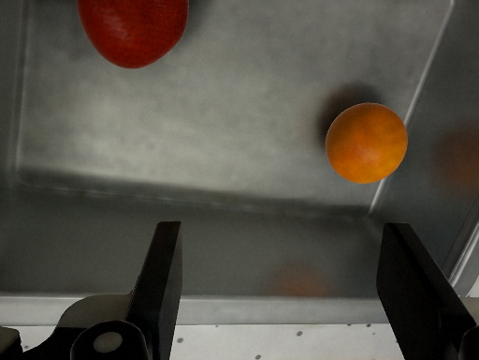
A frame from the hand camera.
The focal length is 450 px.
In the photo, the orange fruit at (372, 149) is found to the right of the gripper.
The surface at (16, 215) is located 13.2 cm from the end effector's fingertips.
Horizontally, the surface at (366, 154) is offset from the gripper to the right.
To be level with the orange fruit at (372, 149), the gripper must still advance 10.3 cm.
The forward offset of the surface at (366, 154) from the gripper's fingertips along the gripper's axis is 10.3 cm.
Taken left-right from the claw, the surface at (445, 232) is located 9.9 cm to the right.
Along the gripper's pointing direction, the surface at (445, 232) lies ahead of the fingertips by 10.4 cm.
